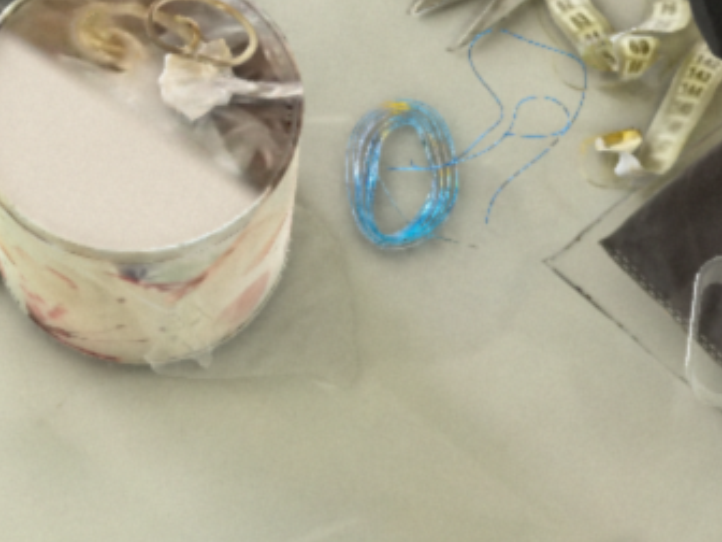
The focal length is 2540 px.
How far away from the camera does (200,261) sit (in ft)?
3.26

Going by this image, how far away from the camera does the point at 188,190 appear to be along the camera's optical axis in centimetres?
98.7

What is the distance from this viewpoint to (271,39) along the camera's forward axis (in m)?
1.02

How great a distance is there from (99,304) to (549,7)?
271 mm

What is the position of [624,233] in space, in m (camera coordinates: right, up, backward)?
(0.113, 0.016, -1.095)

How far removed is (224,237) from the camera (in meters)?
0.99

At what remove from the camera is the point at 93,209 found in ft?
3.22

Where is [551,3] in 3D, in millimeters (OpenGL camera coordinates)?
(87, 122, -1160)

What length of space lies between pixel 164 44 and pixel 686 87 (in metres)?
0.26

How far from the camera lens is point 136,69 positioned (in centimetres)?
100.9

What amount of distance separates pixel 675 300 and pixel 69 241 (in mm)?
273

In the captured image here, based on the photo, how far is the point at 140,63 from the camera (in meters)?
1.01

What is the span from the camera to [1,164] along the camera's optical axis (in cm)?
98.6

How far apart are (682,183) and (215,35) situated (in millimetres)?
226
